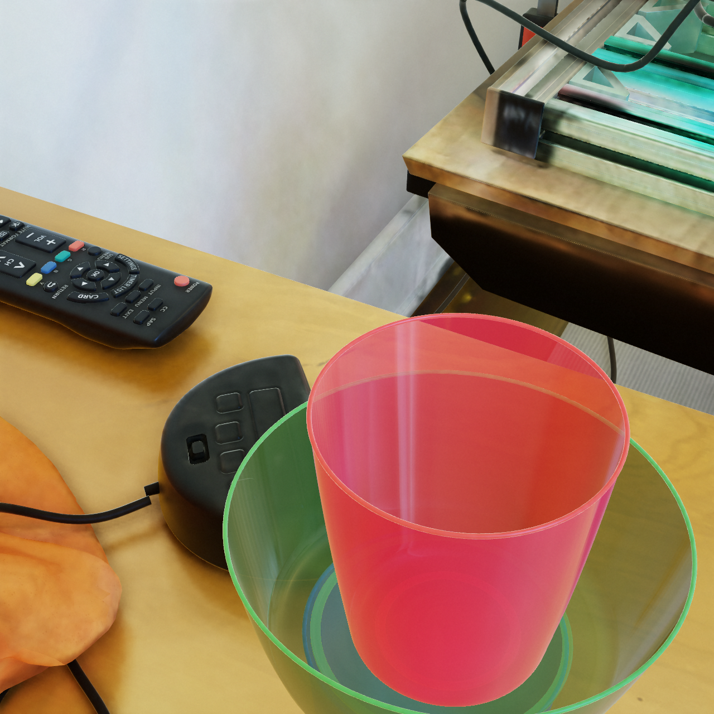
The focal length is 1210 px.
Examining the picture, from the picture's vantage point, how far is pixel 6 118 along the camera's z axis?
91.2cm

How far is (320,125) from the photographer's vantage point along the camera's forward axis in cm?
141.3

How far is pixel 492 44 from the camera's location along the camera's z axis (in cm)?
188.4

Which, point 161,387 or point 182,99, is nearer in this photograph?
point 161,387

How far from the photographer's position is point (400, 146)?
166.7cm

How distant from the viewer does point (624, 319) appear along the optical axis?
2.486 ft

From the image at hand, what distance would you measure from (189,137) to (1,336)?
61.9cm

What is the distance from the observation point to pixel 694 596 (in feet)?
1.518

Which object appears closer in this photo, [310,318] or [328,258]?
[310,318]

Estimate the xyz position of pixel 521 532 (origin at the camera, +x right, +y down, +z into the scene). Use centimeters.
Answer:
(3.5, 3.7, 25.7)

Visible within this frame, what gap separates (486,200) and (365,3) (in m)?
0.722

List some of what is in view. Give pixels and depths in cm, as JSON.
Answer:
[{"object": "black remote control", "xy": [157, 298], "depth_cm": 56.4}, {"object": "black power cord", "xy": [46, 515], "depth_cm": 46.2}, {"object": "pink cup", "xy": [450, 512], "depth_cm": 35.2}]

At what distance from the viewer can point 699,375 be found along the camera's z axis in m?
1.743

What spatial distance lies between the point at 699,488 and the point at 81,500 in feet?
0.841

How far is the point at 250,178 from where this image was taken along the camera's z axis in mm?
1296

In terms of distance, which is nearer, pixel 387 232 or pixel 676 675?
pixel 676 675

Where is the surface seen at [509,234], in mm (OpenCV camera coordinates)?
(96, -77, 764)

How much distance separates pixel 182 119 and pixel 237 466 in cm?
73.9
